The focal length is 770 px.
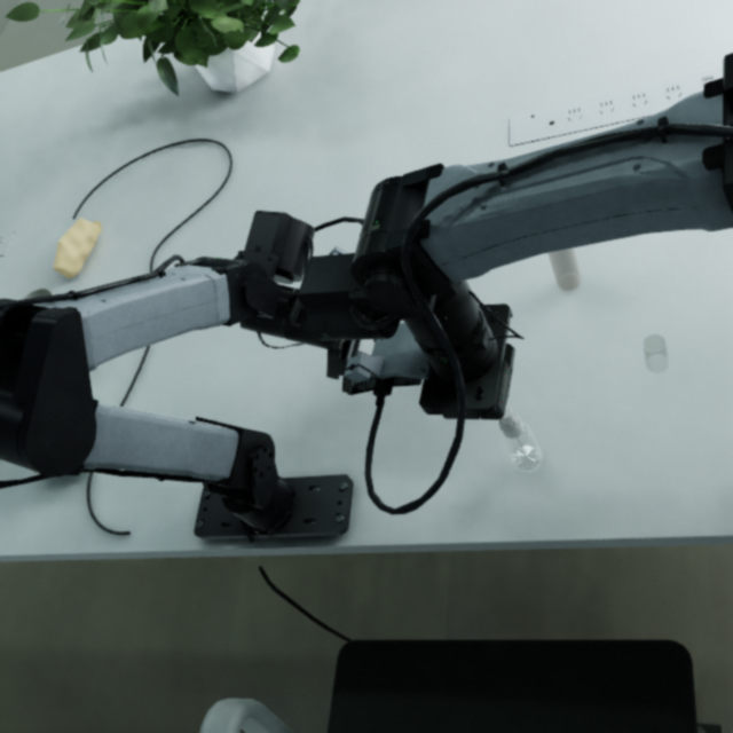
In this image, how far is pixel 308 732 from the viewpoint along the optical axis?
151.0cm

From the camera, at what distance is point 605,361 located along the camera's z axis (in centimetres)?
85.7

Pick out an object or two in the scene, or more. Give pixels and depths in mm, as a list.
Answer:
- clear pump bottle (517, 439): 768 mm
- green potted plant (212, 28): 1189 mm
- clear bottle cover (657, 349): 795 mm

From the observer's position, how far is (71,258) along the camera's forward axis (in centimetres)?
128.7

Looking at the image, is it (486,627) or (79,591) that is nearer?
(486,627)

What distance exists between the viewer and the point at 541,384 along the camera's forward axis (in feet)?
2.861

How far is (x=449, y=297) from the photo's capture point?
55.7 centimetres

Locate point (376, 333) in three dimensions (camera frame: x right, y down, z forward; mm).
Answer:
(8, -25, 598)

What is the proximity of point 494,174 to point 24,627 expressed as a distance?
1.872 m

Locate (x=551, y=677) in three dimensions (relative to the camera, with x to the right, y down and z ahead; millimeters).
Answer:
(229, 384, 952)

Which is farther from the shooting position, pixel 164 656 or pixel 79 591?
pixel 79 591

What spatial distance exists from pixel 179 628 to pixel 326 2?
135.3 cm

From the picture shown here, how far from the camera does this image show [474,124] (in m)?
1.132

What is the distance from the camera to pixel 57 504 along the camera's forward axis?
3.464 feet

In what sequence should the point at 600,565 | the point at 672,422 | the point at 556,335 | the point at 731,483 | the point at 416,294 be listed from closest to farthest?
the point at 416,294
the point at 731,483
the point at 672,422
the point at 556,335
the point at 600,565

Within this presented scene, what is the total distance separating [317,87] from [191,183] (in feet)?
0.895

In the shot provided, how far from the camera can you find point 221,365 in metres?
1.074

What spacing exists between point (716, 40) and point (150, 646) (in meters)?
1.601
